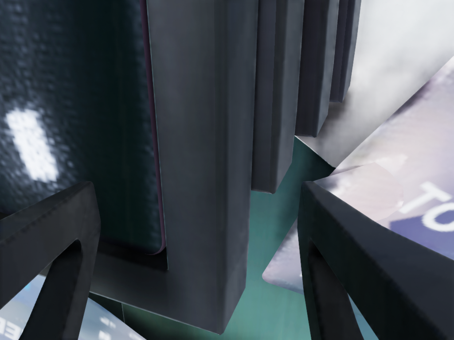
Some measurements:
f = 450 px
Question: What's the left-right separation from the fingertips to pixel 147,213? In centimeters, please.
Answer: Left by 1.6 cm.

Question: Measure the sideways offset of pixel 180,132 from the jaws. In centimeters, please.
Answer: Left by 0.4 cm.

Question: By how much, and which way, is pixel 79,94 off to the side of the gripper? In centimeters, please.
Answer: Left by 3.2 cm.

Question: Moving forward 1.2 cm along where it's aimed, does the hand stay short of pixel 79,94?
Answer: Yes.

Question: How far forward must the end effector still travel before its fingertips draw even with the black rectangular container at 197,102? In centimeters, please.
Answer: 0.5 cm.

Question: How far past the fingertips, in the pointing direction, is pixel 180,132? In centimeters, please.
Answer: 0.6 cm.

